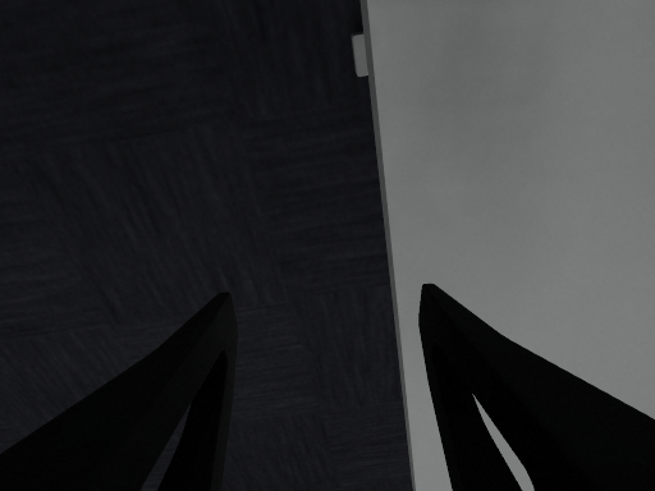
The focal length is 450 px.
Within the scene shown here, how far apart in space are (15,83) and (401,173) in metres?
0.967

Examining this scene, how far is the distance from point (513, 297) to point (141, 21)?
0.845 meters

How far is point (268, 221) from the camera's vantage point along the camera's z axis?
41.92 inches

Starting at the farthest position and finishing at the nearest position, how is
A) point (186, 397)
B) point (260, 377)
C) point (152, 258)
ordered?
point (260, 377) > point (152, 258) > point (186, 397)

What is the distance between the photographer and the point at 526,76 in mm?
171

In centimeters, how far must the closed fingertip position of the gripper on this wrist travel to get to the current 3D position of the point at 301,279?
105.3

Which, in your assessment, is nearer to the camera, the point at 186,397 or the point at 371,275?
the point at 186,397

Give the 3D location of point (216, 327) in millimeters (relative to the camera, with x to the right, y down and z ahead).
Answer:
(-25, 18, 99)

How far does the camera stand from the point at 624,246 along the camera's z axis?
0.721 ft

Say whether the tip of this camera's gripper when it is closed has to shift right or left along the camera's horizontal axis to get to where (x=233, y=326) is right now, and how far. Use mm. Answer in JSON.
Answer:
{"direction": "left", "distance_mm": 24}

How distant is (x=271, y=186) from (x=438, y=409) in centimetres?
93.5

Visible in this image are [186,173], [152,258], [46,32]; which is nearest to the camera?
[46,32]

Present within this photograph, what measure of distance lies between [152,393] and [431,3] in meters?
0.152

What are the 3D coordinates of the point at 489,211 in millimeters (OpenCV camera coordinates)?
(74, -16, 205)

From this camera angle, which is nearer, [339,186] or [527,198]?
[527,198]

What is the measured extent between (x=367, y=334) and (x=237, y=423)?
58.5cm

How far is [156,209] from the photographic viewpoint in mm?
1033

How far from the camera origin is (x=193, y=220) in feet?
3.460

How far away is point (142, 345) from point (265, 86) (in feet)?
2.716

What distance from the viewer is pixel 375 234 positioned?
3.602ft

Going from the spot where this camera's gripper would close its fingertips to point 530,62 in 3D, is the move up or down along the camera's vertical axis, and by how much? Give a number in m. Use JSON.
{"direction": "up", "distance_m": 0.085}

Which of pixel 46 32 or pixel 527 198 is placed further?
pixel 46 32

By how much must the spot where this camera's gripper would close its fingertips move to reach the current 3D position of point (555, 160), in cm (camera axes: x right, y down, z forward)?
(9.8, -5.3, 7.3)

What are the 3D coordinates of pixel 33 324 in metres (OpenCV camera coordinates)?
(-0.800, 0.214, 1.218)

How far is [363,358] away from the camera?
1.351 m

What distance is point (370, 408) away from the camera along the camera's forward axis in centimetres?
149.1

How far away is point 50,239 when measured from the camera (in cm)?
106.8
